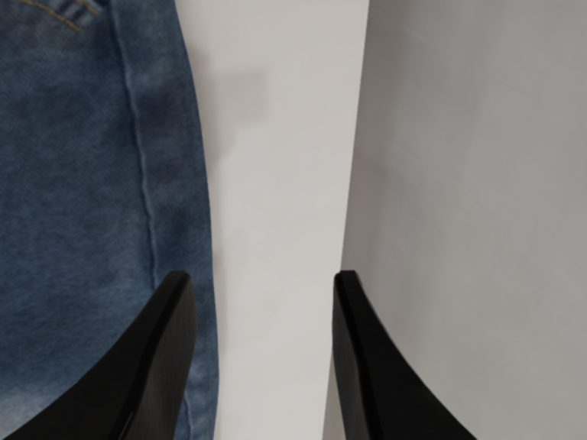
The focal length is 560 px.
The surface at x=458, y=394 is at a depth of 37.3 cm.
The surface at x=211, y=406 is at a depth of 27.1 cm.
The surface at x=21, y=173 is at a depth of 15.8 cm.
